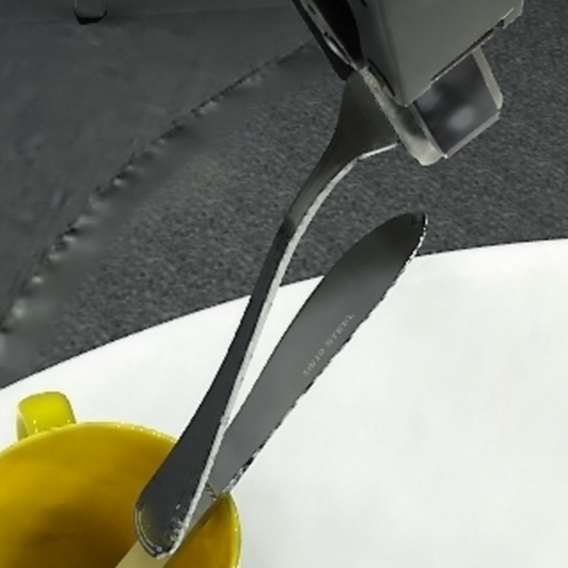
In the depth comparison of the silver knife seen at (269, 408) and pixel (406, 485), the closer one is the silver knife seen at (269, 408).
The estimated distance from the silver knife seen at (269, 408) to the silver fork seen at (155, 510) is 5 cm.
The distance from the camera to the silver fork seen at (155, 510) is 32 cm.
